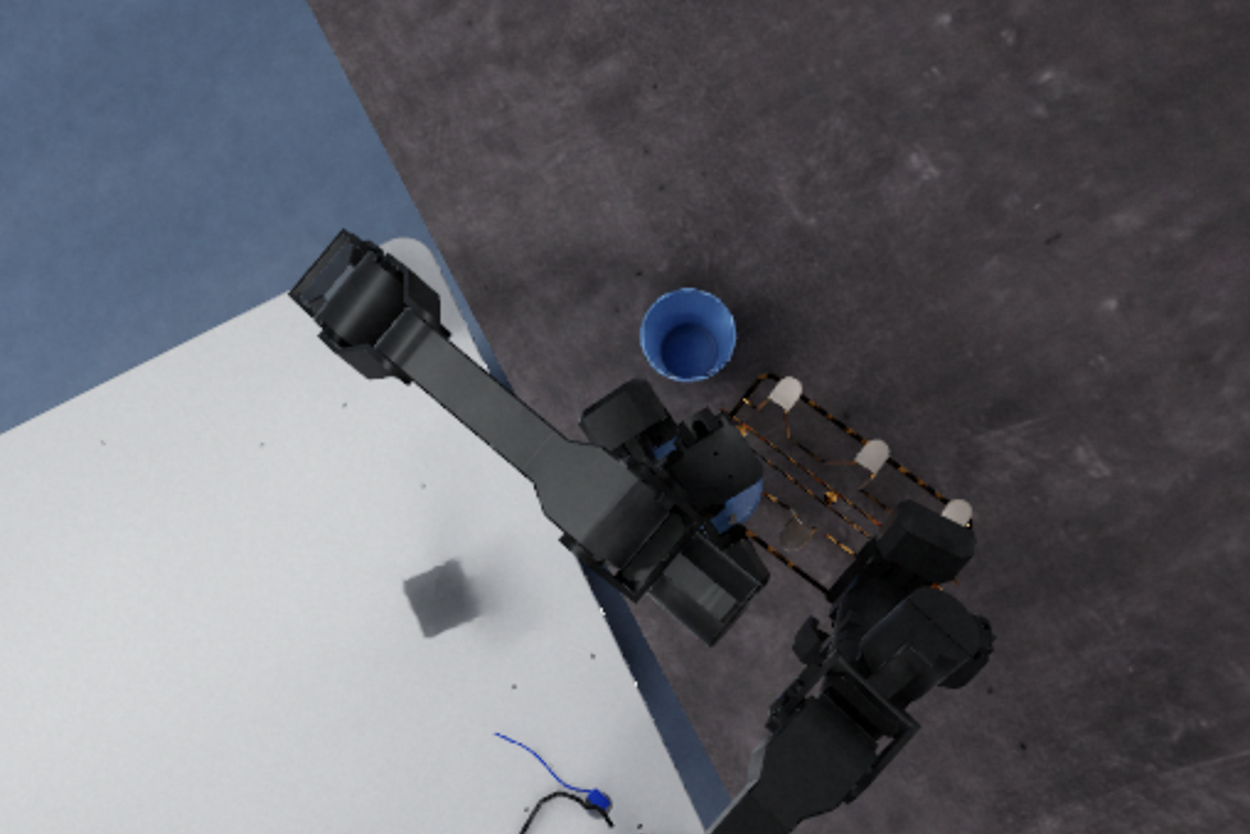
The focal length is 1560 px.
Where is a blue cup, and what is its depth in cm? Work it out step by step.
Position in the image: (687, 335)
Edge pixels: (639, 334), (735, 334)
Apparent size = 735 - 639 = 96 px
Actual size ~ 8.5 cm
Depth = focal length * actual size / apparent size = 1560 * 8.5 / 96 = 138.1 cm
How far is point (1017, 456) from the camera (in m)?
1.415
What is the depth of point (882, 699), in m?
1.077
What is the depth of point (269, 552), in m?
1.531
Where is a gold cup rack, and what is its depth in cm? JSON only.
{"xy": [781, 397], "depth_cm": 131.4}
